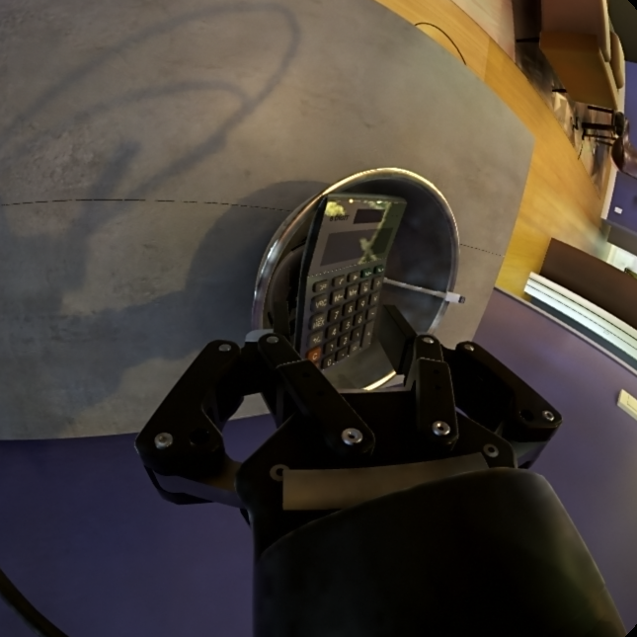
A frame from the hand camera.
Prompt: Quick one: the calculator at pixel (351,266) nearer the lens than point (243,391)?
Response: No.

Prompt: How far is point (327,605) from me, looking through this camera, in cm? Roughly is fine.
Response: Roughly 3 cm.

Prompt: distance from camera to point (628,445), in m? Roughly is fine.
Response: Roughly 0.37 m.

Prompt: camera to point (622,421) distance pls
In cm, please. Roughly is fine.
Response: Roughly 45 cm.

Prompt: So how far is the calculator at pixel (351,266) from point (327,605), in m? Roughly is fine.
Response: Roughly 0.21 m.

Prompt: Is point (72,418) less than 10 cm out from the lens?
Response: No.

